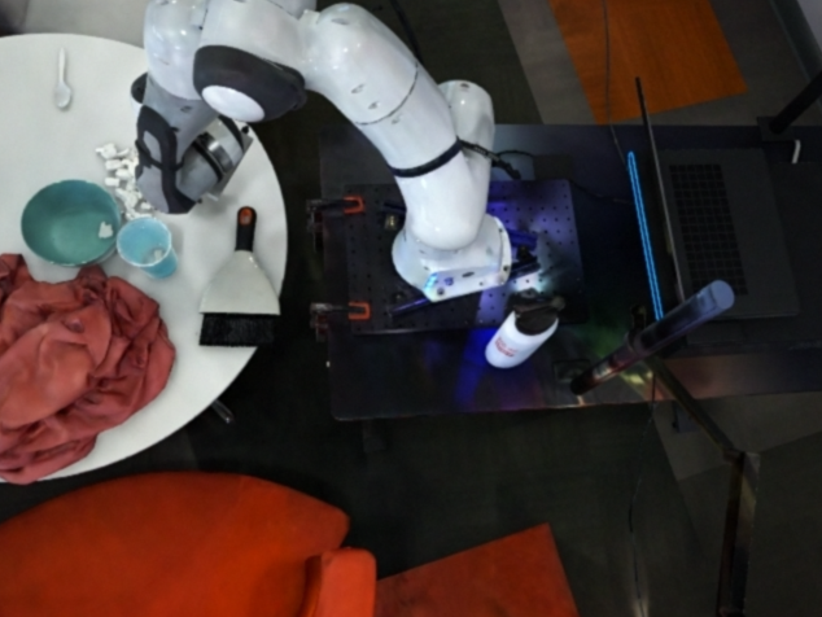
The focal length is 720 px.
To pick up the blue plastic cup, how wide is it across?
Roughly 0.4 feet
Depth reading at the white bottle at 502,348?
Roughly 4.1 feet
From where this photo was taken, how far away is the blue plastic cup?
Roughly 4.4 feet
